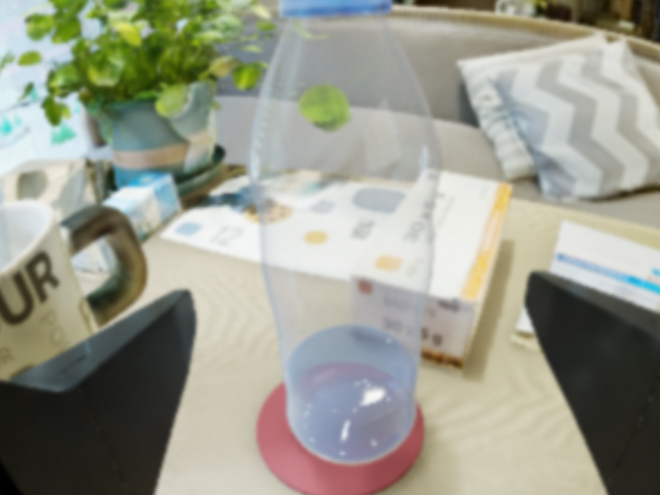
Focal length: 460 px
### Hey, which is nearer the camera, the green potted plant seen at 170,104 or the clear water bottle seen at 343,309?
The clear water bottle is the nearer one.

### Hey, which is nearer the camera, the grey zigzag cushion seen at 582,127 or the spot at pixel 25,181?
The spot at pixel 25,181 is the nearer one.

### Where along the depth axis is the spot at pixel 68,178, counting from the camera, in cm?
Its depth is about 47.7cm.

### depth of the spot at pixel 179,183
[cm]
I'd say 46.2cm.

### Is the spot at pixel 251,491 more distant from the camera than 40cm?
no

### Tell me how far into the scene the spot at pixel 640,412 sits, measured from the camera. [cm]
About 6.7cm.

